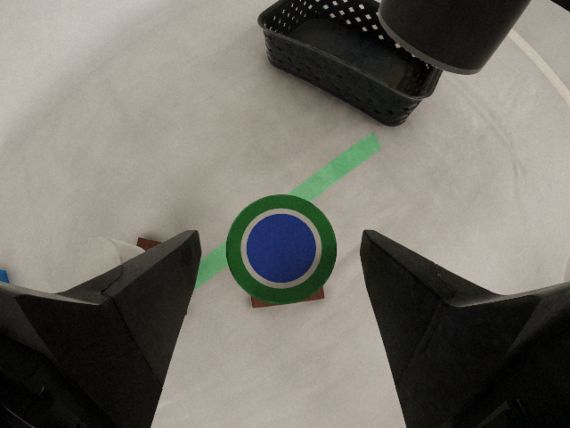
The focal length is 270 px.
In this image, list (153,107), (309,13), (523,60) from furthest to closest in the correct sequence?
(523,60), (309,13), (153,107)

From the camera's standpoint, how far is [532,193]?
9.62 inches

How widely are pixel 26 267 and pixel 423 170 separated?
0.482 m

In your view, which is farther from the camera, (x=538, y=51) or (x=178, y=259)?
(x=538, y=51)

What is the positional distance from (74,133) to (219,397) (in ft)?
1.161

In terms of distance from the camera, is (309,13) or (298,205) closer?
(298,205)

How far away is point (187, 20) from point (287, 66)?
0.202 m

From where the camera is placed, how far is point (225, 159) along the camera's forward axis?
0.828ft

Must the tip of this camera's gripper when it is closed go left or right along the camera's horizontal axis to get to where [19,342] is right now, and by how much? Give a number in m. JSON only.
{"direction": "left", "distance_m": 0.050}

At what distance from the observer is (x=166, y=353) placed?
0.226 feet

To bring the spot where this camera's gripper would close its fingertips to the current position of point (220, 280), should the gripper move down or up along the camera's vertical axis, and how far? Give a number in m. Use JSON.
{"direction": "down", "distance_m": 0.046}

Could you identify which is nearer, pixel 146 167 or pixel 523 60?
pixel 146 167

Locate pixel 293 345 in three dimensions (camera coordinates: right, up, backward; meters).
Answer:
(0.007, -0.111, -0.209)

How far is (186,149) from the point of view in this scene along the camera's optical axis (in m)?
0.256

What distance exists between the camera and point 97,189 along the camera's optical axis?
0.246 m

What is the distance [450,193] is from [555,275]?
0.681ft

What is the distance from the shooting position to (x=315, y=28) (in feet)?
0.981

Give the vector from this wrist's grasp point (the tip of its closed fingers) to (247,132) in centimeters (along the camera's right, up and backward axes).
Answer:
(-3.6, 9.3, -16.0)

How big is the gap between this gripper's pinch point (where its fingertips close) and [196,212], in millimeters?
161

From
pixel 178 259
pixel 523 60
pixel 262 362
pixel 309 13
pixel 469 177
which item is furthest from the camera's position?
pixel 523 60

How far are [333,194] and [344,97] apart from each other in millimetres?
109

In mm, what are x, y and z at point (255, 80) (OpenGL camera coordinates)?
(-34, 150, -278)

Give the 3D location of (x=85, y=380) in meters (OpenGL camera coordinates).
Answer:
(-0.040, -0.033, -0.036)

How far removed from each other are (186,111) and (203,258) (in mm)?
162

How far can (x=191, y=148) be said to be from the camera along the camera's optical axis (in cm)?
25.6

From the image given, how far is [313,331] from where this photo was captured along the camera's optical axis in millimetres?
213

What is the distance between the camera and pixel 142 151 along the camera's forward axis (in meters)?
0.257
